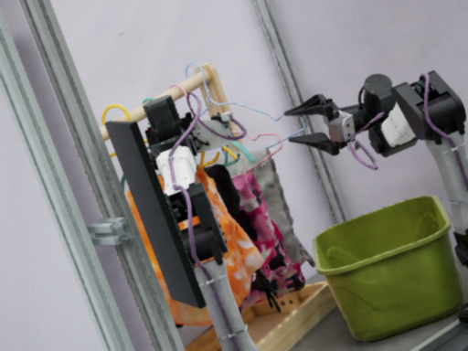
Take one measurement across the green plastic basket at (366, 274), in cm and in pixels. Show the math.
Physical size ≈ 25.0 cm
Edge pixels: (331, 292), (453, 249)
Size in the image = sqrt((453 - 331)^2 + (292 - 249)^2) = 129 px
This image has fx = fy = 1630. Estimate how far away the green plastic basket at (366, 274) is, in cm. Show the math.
Distance from the camera = focal length * physical size / size in the image = 1630 * 25.0 / 129 = 315.9 cm
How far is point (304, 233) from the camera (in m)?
3.85
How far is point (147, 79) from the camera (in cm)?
361.6
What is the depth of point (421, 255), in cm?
313.2
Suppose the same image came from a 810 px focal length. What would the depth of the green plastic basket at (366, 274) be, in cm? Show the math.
Distance from the camera = focal length * physical size / size in the image = 810 * 25.0 / 129 = 157.0 cm
